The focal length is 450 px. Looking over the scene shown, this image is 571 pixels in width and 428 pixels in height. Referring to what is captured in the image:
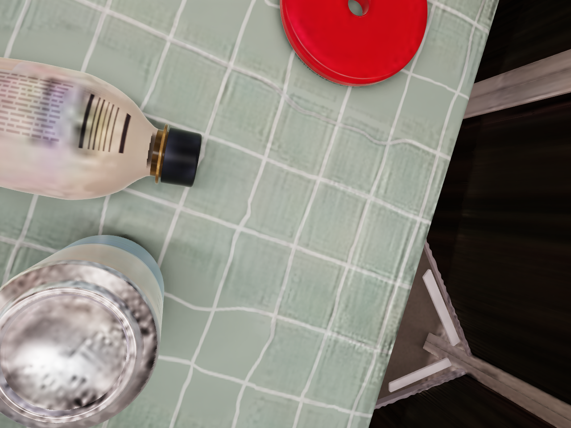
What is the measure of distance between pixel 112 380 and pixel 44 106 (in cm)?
12.2

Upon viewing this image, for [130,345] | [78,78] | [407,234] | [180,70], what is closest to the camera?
[130,345]

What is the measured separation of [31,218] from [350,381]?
225 millimetres

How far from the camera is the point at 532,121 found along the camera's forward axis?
51.7 centimetres

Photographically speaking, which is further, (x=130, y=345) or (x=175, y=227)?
(x=175, y=227)

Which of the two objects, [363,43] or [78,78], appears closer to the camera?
[78,78]

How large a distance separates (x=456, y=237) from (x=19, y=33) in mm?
705

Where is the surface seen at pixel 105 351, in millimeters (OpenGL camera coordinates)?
(-67, -51, -168)

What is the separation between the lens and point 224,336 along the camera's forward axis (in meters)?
0.285

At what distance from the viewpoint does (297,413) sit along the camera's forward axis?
0.980ft

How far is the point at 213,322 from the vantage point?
283 millimetres

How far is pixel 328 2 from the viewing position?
0.917ft

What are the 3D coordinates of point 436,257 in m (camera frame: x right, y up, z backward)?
(0.296, -0.085, -0.890)

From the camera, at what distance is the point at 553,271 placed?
0.600 m

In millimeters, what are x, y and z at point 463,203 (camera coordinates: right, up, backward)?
(280, 17, -713)

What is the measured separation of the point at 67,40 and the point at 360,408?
29.6 centimetres

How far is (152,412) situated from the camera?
276 millimetres

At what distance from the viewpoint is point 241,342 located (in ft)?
0.943

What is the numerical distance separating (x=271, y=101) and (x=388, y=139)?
8.3 cm

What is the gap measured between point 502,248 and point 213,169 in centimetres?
55.3

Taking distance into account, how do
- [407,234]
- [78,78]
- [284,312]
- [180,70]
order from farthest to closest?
[407,234] → [284,312] → [180,70] → [78,78]

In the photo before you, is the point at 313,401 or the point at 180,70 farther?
the point at 313,401

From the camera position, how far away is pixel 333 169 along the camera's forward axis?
29.6cm
